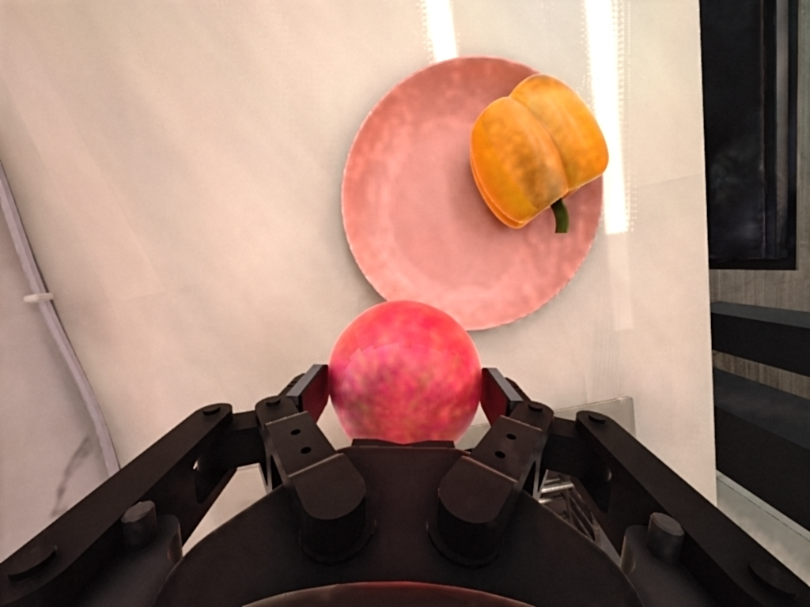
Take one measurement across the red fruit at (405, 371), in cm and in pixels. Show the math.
True size ≈ 7.6 cm
Opposite edges: (328, 371), (481, 371)
Size in pixels = 481 - 328 = 153 px
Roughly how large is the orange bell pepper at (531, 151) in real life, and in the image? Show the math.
True size ≈ 7.8 cm
Opposite edges: (477, 118), (585, 184)
Size in pixels = √((585 - 477)² + (184 - 118)²) = 127 px
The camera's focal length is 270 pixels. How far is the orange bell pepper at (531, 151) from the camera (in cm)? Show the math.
Depth = focal length · true size / size in pixels = 270 · 7.8 / 127 = 16.6 cm
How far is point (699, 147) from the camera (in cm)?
22.5
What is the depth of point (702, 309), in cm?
24.6
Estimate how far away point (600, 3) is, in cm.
21.0
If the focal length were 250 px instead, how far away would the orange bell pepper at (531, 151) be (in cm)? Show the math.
Depth = focal length · true size / size in pixels = 250 · 7.8 / 127 = 15.4 cm
